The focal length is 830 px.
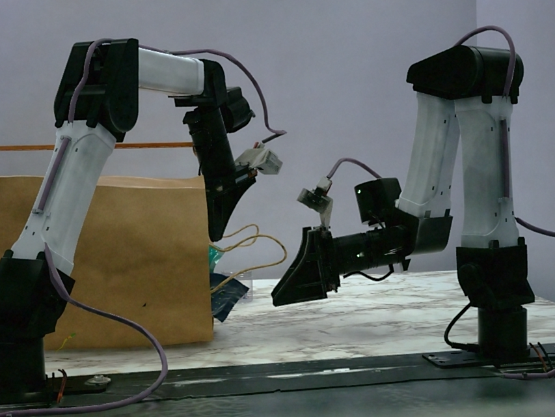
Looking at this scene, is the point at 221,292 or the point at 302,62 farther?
the point at 302,62

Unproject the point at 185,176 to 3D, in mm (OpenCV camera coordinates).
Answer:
(-198, -69, 1789)

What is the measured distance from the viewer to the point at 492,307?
1.039m

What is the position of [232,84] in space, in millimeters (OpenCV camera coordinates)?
(-96, -266, 1789)

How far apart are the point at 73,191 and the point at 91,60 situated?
0.685 feet

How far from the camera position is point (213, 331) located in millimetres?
1289

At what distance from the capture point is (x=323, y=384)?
3.196ft

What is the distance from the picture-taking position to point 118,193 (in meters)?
1.162

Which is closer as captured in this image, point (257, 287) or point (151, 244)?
point (151, 244)

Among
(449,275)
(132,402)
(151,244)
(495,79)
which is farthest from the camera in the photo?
(449,275)

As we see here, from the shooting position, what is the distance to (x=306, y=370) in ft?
3.407

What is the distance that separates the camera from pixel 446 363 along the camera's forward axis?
1.040 m

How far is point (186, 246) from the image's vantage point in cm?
113.3

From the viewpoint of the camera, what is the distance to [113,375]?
3.397 ft

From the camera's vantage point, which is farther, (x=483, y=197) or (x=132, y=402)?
(x=483, y=197)

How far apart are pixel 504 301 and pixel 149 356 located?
47.9 centimetres

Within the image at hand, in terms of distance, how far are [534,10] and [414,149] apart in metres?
0.619

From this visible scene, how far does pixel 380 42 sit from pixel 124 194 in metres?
0.877

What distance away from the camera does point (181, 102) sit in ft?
4.334

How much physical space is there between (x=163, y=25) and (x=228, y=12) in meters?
0.141

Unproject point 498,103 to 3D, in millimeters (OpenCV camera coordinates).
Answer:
(282, -134, 1059)

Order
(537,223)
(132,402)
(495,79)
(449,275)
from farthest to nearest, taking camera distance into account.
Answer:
(449,275) > (537,223) > (495,79) > (132,402)

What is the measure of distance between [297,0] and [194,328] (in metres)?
0.894
